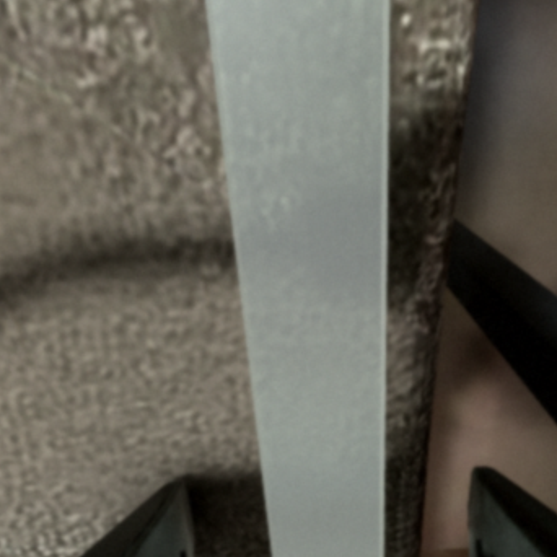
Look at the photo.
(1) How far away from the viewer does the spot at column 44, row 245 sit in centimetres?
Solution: 8
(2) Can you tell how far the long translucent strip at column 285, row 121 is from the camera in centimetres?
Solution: 6
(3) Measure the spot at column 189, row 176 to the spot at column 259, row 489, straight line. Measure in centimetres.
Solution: 6
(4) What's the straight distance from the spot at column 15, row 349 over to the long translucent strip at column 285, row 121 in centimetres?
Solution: 6
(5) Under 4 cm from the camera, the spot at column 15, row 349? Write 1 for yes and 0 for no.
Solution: 0
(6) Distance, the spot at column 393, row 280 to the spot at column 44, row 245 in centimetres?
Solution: 5
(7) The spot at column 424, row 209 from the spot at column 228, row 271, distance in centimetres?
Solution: 3
